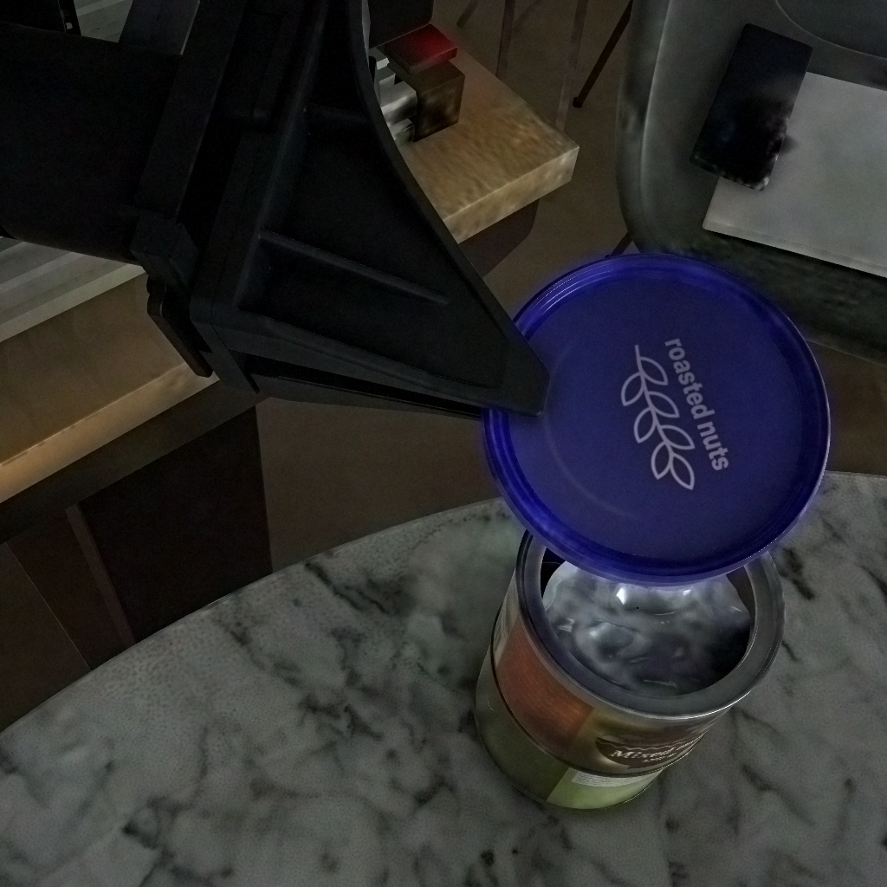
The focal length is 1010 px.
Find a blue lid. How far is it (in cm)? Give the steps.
Position in the image: (689, 442)
Endpoints: (603, 577), (715, 265)
Span in the image = sqrt((715 - 603)^2 + (577 - 265)^2) = 331 px
Real span ≈ 8.7 cm
Distance = focal length * real span / span in the image = 1010 * 8.7 / 331 = 26.5 cm
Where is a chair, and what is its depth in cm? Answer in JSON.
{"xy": [570, 64], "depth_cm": 149.9}
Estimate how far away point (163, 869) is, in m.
0.376
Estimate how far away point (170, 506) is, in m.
0.694
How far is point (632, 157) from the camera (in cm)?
89.8
